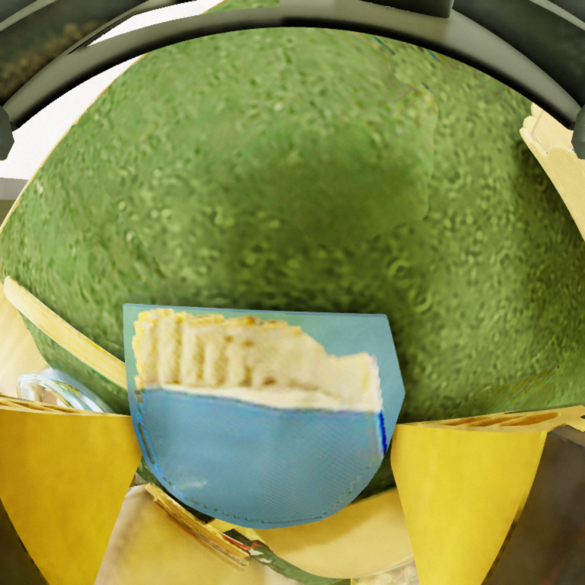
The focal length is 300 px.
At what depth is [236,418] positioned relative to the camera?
7.3 cm

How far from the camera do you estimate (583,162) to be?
36mm

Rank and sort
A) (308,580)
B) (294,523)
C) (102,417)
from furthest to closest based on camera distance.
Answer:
(308,580)
(294,523)
(102,417)

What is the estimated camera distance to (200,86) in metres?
0.06

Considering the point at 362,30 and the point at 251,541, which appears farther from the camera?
the point at 251,541

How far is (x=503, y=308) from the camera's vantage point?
72 mm

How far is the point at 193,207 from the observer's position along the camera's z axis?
2.71 inches

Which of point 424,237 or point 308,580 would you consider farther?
point 308,580

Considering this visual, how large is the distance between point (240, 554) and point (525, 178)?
0.17 meters

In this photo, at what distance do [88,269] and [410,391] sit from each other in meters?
0.10

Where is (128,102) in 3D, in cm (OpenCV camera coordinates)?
(-4.6, -5.4, 6.2)

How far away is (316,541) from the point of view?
0.09 m

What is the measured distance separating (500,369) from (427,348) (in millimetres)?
30

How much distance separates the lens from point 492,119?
0.197 ft

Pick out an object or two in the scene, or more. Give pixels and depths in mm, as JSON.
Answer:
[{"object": "light blue ribbon coil", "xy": [23, 385], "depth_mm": 79}, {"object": "short stick", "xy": [220, 539], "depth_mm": 86}, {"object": "craft stick", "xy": [58, 327], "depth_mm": 75}]

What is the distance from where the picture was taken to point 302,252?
0.232 ft

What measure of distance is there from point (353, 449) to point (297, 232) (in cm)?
6.2

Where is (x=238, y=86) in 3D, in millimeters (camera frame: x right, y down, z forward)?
(-14, -52, 62)
